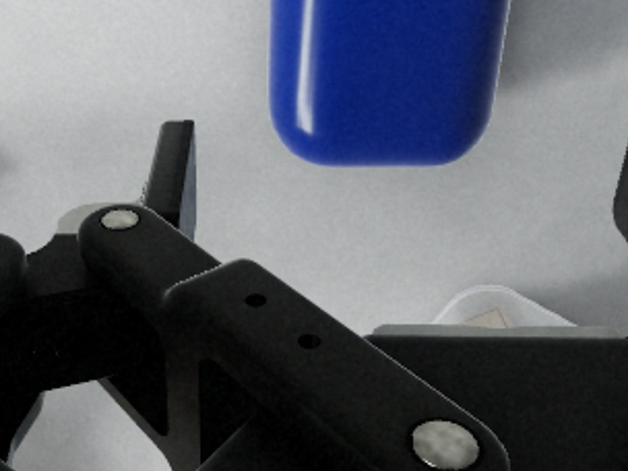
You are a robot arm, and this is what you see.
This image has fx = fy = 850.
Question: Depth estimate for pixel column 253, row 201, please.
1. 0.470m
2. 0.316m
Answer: 2. 0.316m

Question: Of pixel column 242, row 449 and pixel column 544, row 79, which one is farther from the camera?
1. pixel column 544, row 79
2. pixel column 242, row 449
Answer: 1. pixel column 544, row 79

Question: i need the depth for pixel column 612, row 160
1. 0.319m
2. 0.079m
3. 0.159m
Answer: 1. 0.319m

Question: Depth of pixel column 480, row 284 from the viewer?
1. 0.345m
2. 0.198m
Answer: 1. 0.345m

